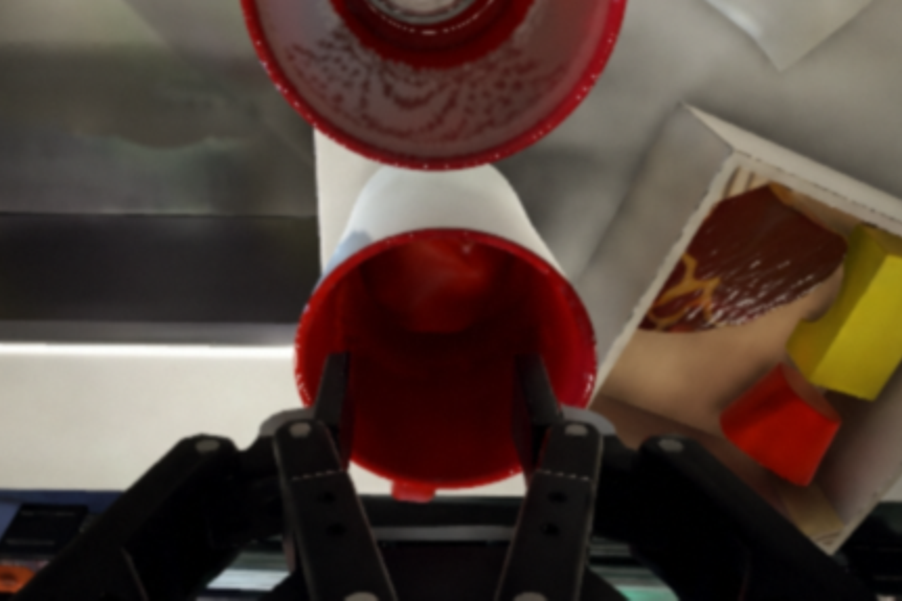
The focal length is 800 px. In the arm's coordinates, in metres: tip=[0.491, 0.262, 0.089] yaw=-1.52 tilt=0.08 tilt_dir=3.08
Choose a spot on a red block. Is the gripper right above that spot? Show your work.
Red block: at (779, 430)
Spot straight below the gripper: (432, 269)
Error right in the picture ≈ 0.140 m
Error up in the picture ≈ -0.074 m
Picture right, in the arm's axes = (cos(yaw), sin(yaw)) = (cos(-1.52), sin(-1.52)) = (0.051, -0.999)
Picture up, in the arm's axes = (-sin(yaw), cos(yaw)) = (0.999, 0.051)
Move = error right × picture right + error up × picture up = 0.140 × (0.051, -0.999) + (-0.074) × (0.999, 0.051) = (-0.067, -0.144) m
Goal = tip + move = (0.491, 0.262) + (-0.067, -0.144) = (0.424, 0.118) m
Distance to move = √((-0.067)² + (-0.144)²) = 0.159 m
Lined up (within 0.02 m)? 0.159 ≥ 0.02, so no
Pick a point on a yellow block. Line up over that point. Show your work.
Yellow block: at (863, 321)
Spot straight below the gripper: (432, 269)
Error right in the picture ≈ 0.168 m
Error up in the picture ≈ -0.031 m
Picture right, in the arm's axes = (cos(yaw), sin(yaw)) = (cos(-1.52), sin(-1.52)) = (0.051, -0.999)
Picture up, in the arm's axes = (-sin(yaw), cos(yaw)) = (0.999, 0.051)
Move = error right × picture right + error up × picture up = 0.168 × (0.051, -0.999) + (-0.031) × (0.999, 0.051) = (-0.022, -0.169) m
Goal = tip + move = (0.491, 0.262) + (-0.022, -0.169) = (0.469, 0.093) m
Distance to move = √((-0.022)² + (-0.169)²) = 0.170 m
Lined up to begin with (within 0.02 m)? 0.170 ≥ 0.02, so no
